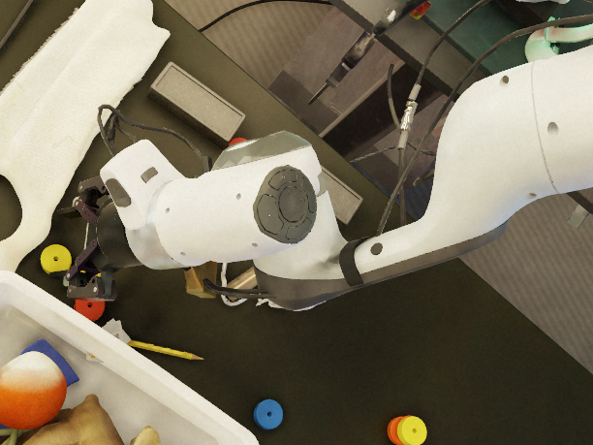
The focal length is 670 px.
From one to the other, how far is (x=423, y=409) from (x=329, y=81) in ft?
1.562

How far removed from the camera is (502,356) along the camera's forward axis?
0.991 m

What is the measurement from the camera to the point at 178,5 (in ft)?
5.775

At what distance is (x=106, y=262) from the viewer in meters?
0.701

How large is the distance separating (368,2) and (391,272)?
0.455m

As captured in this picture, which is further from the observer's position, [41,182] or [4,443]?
[41,182]

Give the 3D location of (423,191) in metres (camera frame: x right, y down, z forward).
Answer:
(0.351, -0.086, 1.896)

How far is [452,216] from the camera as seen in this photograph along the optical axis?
0.582m

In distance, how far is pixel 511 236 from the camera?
196.6 centimetres

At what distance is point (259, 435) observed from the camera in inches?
32.86

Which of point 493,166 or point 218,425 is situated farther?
point 218,425

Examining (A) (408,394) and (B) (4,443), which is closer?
(B) (4,443)

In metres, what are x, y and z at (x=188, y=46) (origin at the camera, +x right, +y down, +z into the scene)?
(-0.152, -0.248, 0.929)

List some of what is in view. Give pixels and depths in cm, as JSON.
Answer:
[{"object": "radish toy", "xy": [39, 391], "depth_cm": 66.1}, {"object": "grey block", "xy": [223, 120], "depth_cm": 88.9}, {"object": "white cloth", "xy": [15, 140], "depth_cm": 78.6}]

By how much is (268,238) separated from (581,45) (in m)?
0.700

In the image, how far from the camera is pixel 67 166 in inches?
31.56

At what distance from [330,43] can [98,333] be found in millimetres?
1115

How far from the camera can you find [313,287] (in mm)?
663
